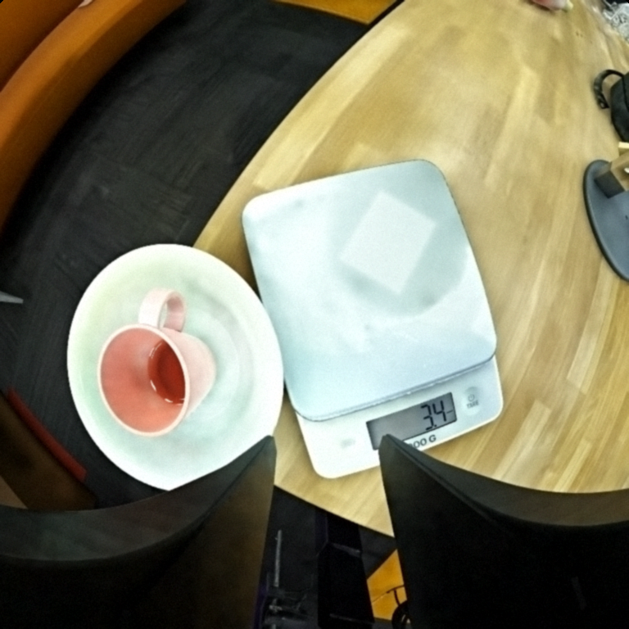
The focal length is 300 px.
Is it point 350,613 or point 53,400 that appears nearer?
point 350,613

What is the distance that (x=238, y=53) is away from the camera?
3.250ft

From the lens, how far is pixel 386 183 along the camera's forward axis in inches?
7.50

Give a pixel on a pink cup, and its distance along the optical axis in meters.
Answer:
(136, 373), 0.177 meters

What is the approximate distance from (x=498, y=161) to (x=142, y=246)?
1077 millimetres

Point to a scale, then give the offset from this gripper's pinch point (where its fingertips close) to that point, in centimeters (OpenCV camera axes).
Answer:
(399, 305), offset (4.8, -5.3, 8.2)

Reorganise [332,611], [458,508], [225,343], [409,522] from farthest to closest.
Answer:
1. [332,611]
2. [225,343]
3. [409,522]
4. [458,508]

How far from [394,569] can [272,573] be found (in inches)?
38.93

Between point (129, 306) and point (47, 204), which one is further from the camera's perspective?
point (47, 204)

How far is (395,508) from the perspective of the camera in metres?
0.079

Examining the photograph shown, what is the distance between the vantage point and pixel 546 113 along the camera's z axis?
8.74 inches

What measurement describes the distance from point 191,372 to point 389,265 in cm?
13.3

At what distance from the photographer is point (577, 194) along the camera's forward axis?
0.712 ft

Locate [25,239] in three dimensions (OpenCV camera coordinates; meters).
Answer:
(-1.383, -0.359, 0.962)

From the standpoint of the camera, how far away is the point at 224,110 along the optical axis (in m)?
0.973

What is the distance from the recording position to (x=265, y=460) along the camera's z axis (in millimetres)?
83

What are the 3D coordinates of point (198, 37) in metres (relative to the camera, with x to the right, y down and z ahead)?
(-0.583, -1.395, 1.002)

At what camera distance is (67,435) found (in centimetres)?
92.0

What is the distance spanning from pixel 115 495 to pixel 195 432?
120.5 cm
